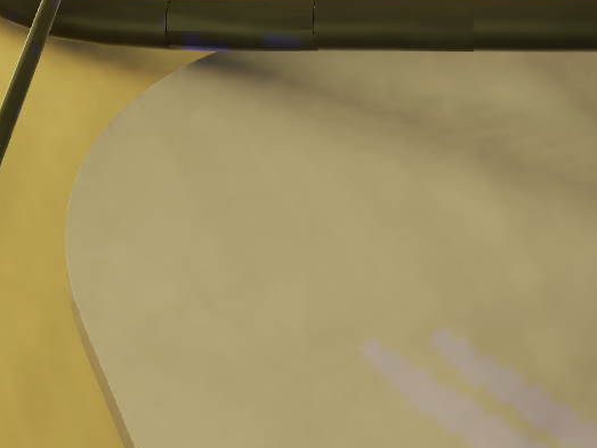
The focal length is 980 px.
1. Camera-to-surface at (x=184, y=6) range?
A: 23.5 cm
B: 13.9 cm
A
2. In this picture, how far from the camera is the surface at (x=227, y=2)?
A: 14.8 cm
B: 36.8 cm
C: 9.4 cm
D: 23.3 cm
D
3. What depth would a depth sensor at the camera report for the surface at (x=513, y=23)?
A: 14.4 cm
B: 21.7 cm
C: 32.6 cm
B
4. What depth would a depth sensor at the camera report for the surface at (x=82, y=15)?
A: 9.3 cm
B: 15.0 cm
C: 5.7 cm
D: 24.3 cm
D
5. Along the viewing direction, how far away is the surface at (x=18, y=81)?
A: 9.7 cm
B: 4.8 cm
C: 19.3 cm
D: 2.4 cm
C
